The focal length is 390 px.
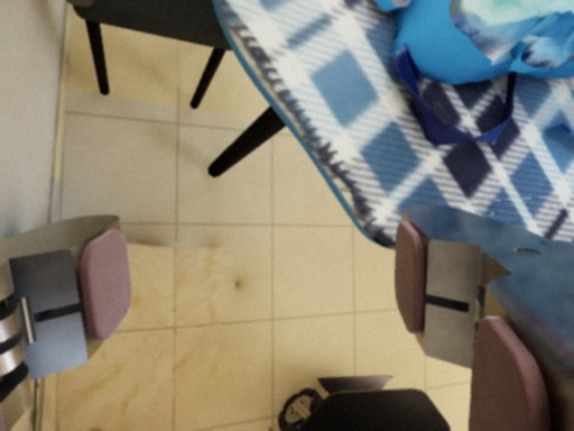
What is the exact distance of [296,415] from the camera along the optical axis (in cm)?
112.0

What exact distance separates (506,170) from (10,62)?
718mm

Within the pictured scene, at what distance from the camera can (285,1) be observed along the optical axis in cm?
30.9

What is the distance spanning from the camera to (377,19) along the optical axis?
34.1 cm

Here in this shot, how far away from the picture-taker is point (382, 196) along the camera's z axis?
0.332m

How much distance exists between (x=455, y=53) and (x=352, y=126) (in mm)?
112

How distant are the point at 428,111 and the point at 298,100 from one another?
109 millimetres

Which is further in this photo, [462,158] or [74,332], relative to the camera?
[462,158]

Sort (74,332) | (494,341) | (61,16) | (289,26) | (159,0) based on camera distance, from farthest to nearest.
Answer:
(61,16)
(159,0)
(289,26)
(74,332)
(494,341)

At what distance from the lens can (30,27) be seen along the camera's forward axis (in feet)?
2.339

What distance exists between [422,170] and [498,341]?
313mm

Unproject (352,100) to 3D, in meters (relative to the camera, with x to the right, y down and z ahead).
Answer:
(0.055, -0.096, 0.327)

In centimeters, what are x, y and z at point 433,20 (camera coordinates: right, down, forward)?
(12.3, -16.3, 32.8)

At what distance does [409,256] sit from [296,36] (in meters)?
0.254

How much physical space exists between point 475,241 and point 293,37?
0.863 feet

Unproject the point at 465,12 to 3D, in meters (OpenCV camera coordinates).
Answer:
(0.148, -0.168, 0.324)

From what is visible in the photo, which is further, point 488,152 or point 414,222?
point 488,152

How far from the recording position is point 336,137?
1.046 ft

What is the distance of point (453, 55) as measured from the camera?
13.27 inches

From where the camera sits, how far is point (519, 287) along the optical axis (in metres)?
0.065

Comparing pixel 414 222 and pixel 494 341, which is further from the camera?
pixel 414 222

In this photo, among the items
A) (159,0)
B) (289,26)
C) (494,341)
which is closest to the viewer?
(494,341)

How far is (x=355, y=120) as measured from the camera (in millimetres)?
327
